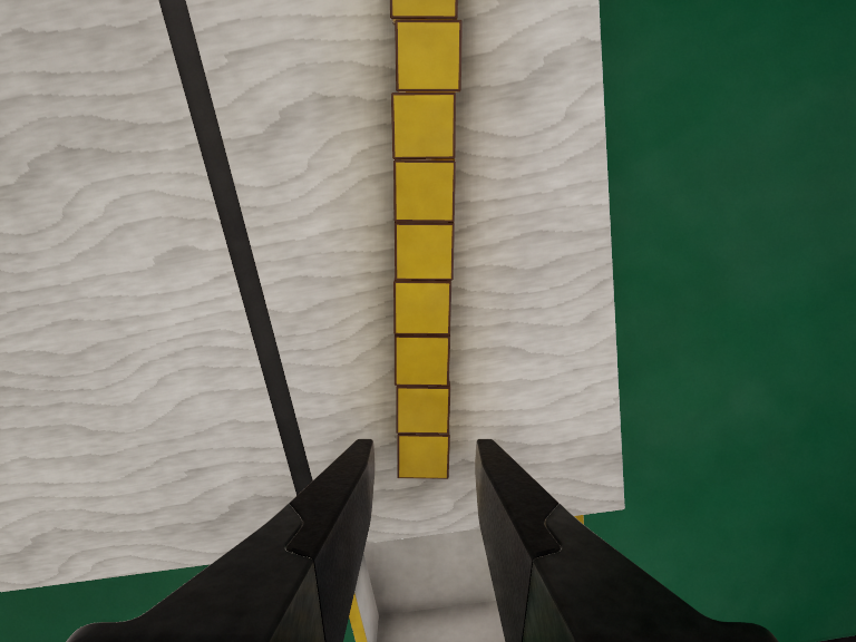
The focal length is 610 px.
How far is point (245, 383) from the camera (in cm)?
17.0
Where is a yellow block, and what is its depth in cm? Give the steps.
Position in the image: (422, 456)
Endpoints: (396, 454), (449, 454)
Size in pixels = 449 - 396 = 53 px
Real size: about 1.4 cm
Distance from the camera = focal length * real size / size in pixels = 610 * 1.4 / 53 = 16.1 cm
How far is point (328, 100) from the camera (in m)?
0.144
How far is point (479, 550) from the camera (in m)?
0.233
